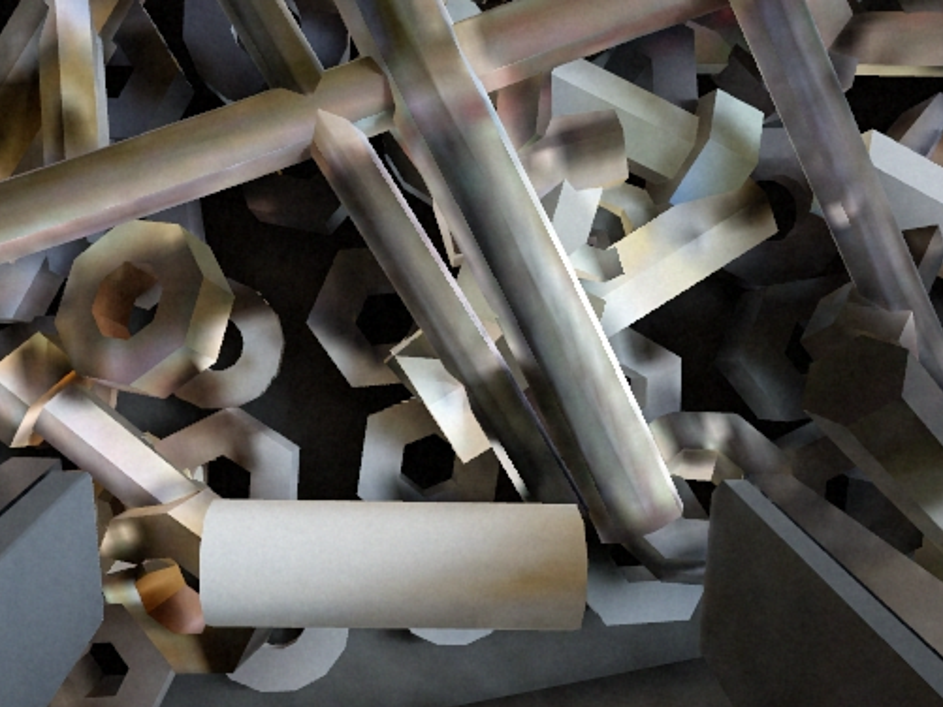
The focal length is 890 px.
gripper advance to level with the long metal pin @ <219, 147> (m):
0.023
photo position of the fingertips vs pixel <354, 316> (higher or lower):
lower
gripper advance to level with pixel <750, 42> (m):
0.027
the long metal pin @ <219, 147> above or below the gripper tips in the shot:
above
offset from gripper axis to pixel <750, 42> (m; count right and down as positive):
[0.035, -0.044]
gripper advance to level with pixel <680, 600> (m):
0.024
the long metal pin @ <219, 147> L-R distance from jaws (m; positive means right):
-0.018
